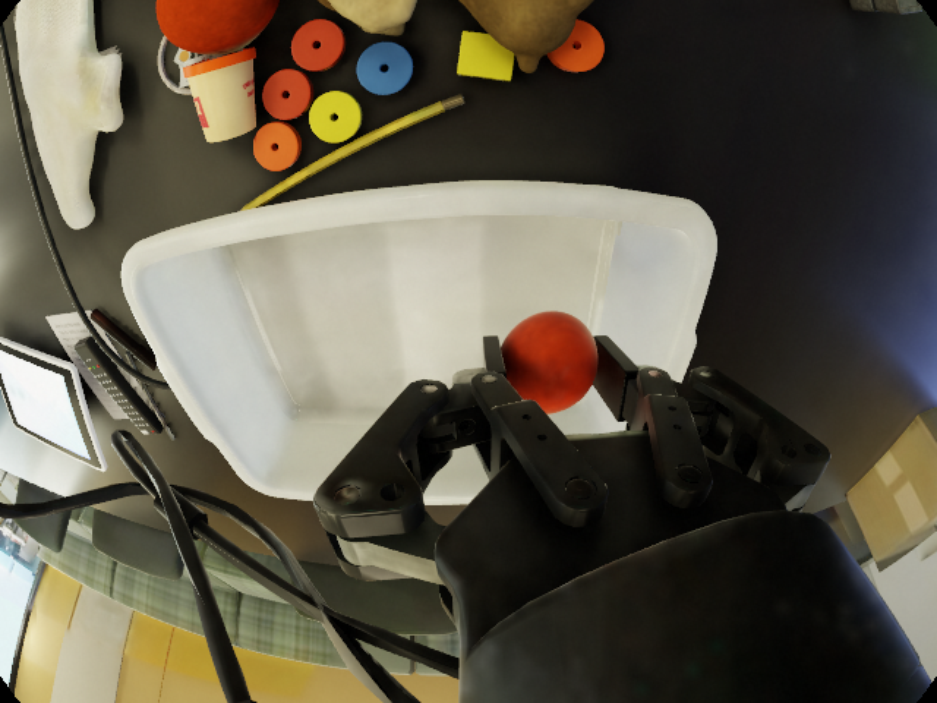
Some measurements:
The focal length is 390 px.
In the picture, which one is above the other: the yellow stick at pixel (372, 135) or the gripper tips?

the yellow stick at pixel (372, 135)

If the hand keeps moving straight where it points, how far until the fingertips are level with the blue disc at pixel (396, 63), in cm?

9.1 cm

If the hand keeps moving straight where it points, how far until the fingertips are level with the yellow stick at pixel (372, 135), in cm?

10.6 cm

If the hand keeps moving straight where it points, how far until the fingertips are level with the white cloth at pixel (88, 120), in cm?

5.9 cm

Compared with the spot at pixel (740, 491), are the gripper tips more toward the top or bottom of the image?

top

